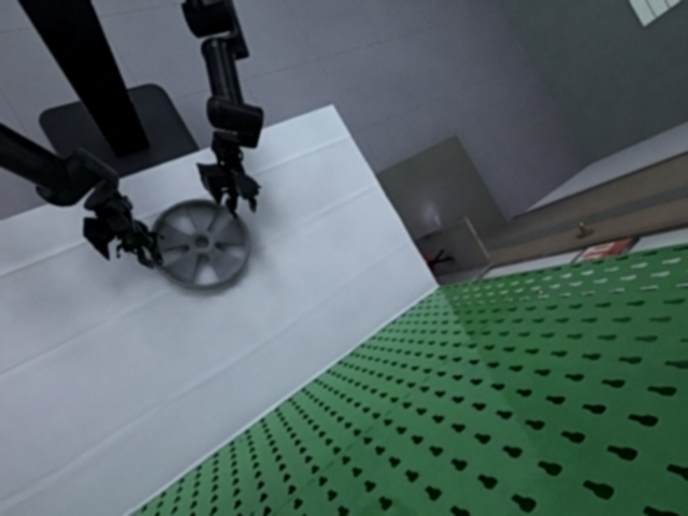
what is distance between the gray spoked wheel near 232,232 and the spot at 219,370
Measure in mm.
438 mm
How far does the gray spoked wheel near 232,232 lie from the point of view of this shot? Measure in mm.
It's roughly 1080 mm from the lens.
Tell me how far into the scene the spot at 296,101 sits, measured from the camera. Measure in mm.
About 2247 mm.
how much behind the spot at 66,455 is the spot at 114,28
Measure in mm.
Just about 1079 mm.
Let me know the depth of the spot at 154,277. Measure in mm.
Close to 991 mm.
